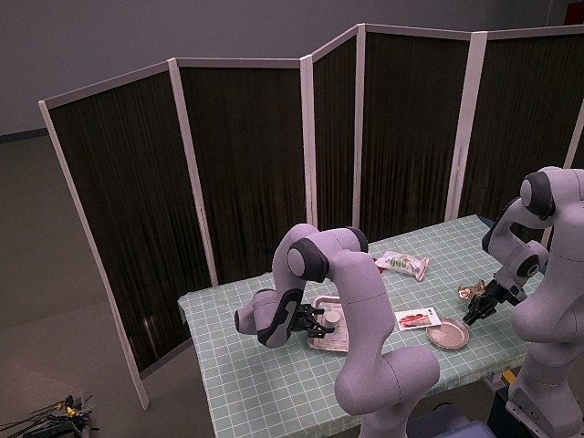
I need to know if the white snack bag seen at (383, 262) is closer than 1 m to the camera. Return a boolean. False
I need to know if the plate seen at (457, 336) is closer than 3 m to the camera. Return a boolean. True
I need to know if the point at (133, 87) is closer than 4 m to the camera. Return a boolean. True
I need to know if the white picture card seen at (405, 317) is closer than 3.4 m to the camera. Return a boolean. True
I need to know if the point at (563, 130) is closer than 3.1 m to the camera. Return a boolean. True
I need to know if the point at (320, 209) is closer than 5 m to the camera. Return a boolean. True
